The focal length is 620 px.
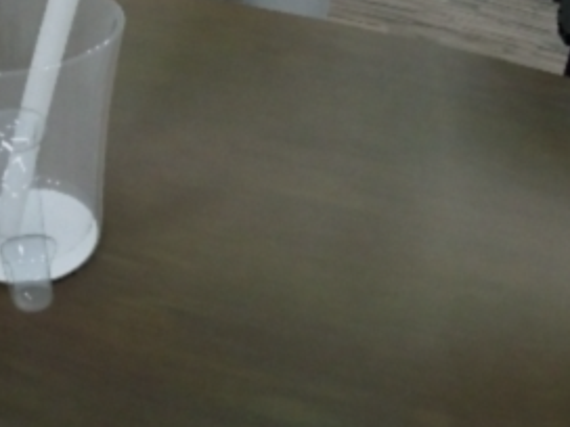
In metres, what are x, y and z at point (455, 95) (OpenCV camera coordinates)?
(0.121, -0.081, 0.424)

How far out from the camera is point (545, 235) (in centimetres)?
31.5

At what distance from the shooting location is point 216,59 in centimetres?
41.1

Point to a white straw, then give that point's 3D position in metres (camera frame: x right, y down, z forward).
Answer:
(57, 9), at (-0.085, -0.076, 0.213)

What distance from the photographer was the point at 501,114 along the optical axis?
0.41 meters

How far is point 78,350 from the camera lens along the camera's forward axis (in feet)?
0.72

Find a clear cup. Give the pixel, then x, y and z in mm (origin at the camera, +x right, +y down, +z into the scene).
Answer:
[49, 132], at (-76, -25, 189)

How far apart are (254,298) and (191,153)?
103 mm

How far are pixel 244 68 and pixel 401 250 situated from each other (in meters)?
0.18

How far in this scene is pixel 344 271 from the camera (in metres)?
0.27

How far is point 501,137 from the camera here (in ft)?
1.27

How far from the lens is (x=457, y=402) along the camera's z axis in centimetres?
22.7

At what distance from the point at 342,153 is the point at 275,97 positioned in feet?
0.22

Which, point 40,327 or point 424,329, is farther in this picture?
point 424,329

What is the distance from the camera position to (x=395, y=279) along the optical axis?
0.28 m

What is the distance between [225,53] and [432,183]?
17.6 cm

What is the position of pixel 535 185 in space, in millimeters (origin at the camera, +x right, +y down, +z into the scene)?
(149, -14, 351)
